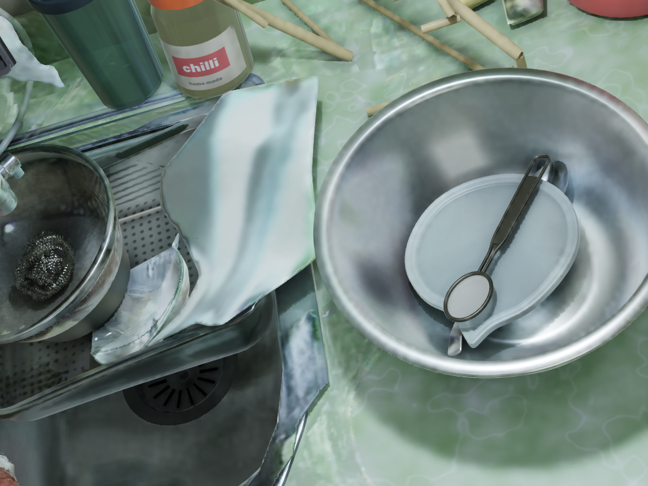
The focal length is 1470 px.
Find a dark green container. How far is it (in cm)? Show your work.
Location: (112, 59)
Edges: (77, 67), (142, 21)
Span in pixels = √((142 − 77)² + (67 − 21)²) = 80 px
True span ≈ 6.8 cm
Distance = focal length × true span / span in pixels = 1470 × 6.8 / 80 = 125.0 cm
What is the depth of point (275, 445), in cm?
106.7
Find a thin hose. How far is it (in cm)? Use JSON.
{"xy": [14, 128], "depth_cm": 130.6}
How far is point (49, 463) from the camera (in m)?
1.293
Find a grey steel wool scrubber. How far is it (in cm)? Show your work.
Location: (39, 269)
Edges: (32, 298), (58, 234)
Span in pixels = √((58 − 32)² + (298 − 234)²) = 69 px
True span ≈ 5.8 cm
Distance = focal length × true span / span in pixels = 1470 × 5.8 / 69 = 123.6 cm
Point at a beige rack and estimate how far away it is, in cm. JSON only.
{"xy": [501, 38], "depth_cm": 113.6}
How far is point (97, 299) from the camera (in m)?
1.195
